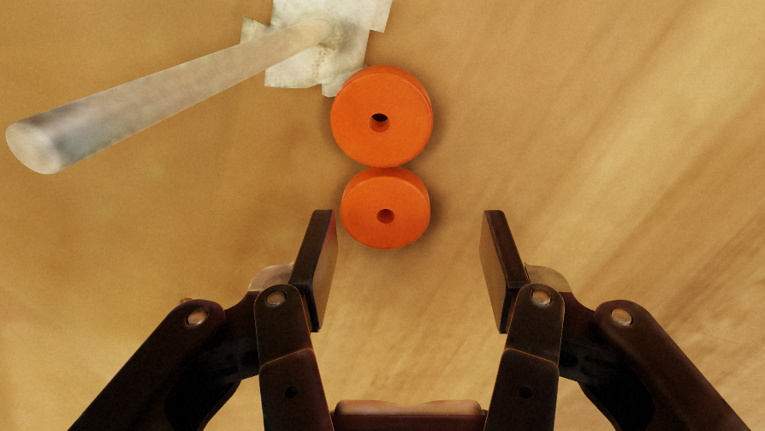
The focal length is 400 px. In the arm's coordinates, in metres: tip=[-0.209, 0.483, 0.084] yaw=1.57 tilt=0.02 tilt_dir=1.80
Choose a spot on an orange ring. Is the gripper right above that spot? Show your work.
Orange ring: at (376, 190)
Spot straight below the gripper: (408, 207)
Error right in the image ≈ -0.013 m
Error up in the image ≈ 0.008 m
Image right, in the arm's axes = (cos(yaw), sin(yaw)) = (cos(1.57), sin(1.57)) = (0.001, 1.000)
Image up, in the arm's axes = (-sin(yaw), cos(yaw)) = (-1.000, 0.001)
Move = error right * image right + error up * image up = -0.013 * (0.001, 1.000) + 0.008 * (-1.000, 0.001) = (-0.008, -0.013) m
Goal = tip + move = (-0.209, 0.483) + (-0.008, -0.013) = (-0.217, 0.470) m
Distance to move = sqrt((-0.008)^2 + (-0.013)^2) = 0.015 m
Lined up (within 0.02 m)? 0.015 < 0.02, so yes
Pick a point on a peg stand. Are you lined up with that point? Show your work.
Peg stand: at (316, 2)
Spot straight below the gripper: (408, 207)
Error right in the image ≈ -0.029 m
Error up in the image ≈ 0.076 m
Image right, in the arm's axes = (cos(yaw), sin(yaw)) = (cos(1.57), sin(1.57)) = (0.001, 1.000)
Image up, in the arm's axes = (-sin(yaw), cos(yaw)) = (-1.000, 0.001)
Move = error right * image right + error up * image up = -0.029 * (0.001, 1.000) + 0.076 * (-1.000, 0.001) = (-0.076, -0.029) m
Goal = tip + move = (-0.209, 0.483) + (-0.076, -0.029) = (-0.285, 0.454) m
Distance to move = sqrt((-0.076)^2 + (-0.029)^2) = 0.081 m
Lined up (within 0.02 m)? 0.081 >= 0.02, so no
